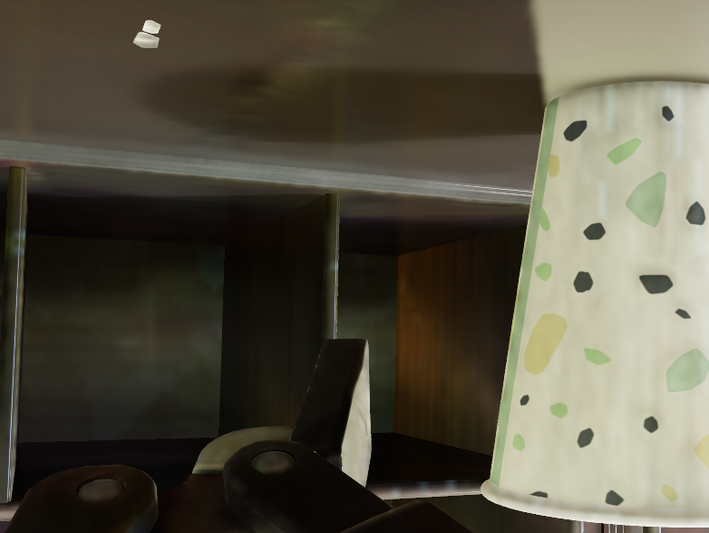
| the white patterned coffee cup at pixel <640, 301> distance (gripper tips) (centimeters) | 7.1 |
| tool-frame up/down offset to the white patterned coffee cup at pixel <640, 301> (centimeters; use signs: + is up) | -1.2 |
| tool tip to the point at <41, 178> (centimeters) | 29.7 |
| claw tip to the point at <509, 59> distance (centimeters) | 9.7 |
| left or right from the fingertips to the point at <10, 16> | left |
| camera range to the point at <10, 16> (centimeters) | 21.3 |
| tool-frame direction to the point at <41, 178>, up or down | down |
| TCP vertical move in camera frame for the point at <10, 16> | up |
